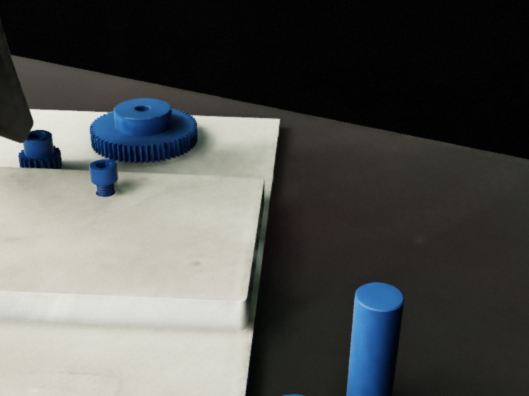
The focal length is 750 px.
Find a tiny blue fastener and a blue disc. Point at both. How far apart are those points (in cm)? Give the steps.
Tiny blue fastener: at (99, 172), depth ≈ 34.8 cm
Blue disc: at (146, 124), depth ≈ 42.6 cm
Difference in the image plane ≈ 3.1 cm
Depth difference = 42.6 - 34.8 = 7.8 cm
Straight-line distance = sqrt(difference in the image plane^2 + depth difference^2) = sqrt(3.1^2 + 7.8^2) = 8.4 cm
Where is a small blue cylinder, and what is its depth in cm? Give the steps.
Location: (366, 371)
Edge pixels: (350, 343), (398, 347)
Span in the image = sqrt((398 - 350)^2 + (347 - 343)^2) = 48 px
Physical span ≈ 1.6 cm
Distance = focal length * physical span / span in the image = 750 * 1.6 / 48 = 25.0 cm
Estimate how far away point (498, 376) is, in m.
0.28
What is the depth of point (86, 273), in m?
0.30
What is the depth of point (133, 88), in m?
0.55
